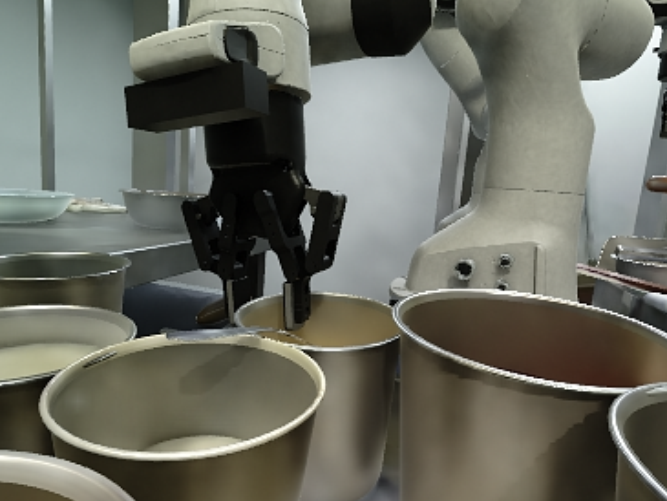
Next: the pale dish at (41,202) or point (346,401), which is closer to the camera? Point (346,401).
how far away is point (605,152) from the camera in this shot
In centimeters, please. 173.3 cm.
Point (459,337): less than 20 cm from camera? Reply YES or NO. NO.
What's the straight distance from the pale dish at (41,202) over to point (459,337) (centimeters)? 69.6 cm.
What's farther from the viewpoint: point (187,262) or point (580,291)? Point (580,291).
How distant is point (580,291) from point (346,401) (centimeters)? 177.0 cm.
